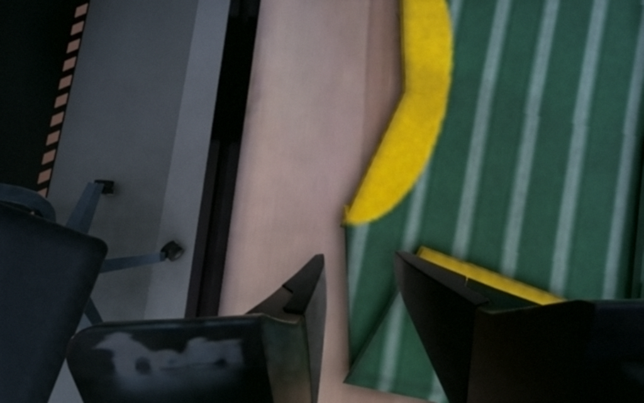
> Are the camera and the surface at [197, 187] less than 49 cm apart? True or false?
false
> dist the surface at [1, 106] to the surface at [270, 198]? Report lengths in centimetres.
A string stretched from the surface at [1, 106] to the surface at [270, 198] would measure 172 cm.
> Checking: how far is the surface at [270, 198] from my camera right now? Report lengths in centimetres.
The image puts the surface at [270, 198] at a depth of 14 cm.
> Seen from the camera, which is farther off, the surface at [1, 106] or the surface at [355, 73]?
In terms of distance to the camera, between the surface at [1, 106] and the surface at [355, 73] the larger belongs to the surface at [1, 106].
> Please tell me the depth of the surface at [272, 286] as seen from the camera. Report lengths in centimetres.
The distance between the lens and the surface at [272, 286] is 13 cm.
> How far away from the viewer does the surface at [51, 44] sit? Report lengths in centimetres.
Looking through the camera, the surface at [51, 44] is about 108 cm away.
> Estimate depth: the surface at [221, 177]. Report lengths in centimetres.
From the look of it, the surface at [221, 177] is 14 cm from the camera.
